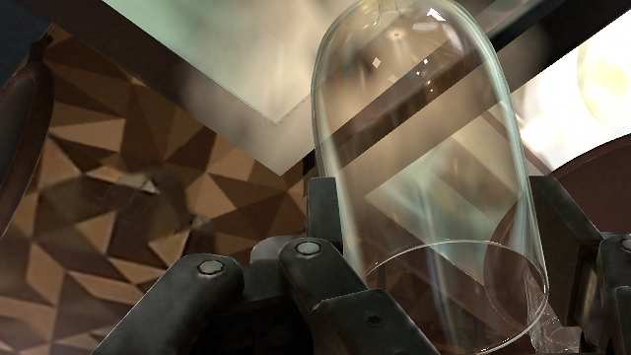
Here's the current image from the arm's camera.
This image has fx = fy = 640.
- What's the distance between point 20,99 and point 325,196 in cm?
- 122.8 centimetres.
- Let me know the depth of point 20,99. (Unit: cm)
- 122.7 centimetres.
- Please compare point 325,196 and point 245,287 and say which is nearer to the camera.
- Point 245,287.
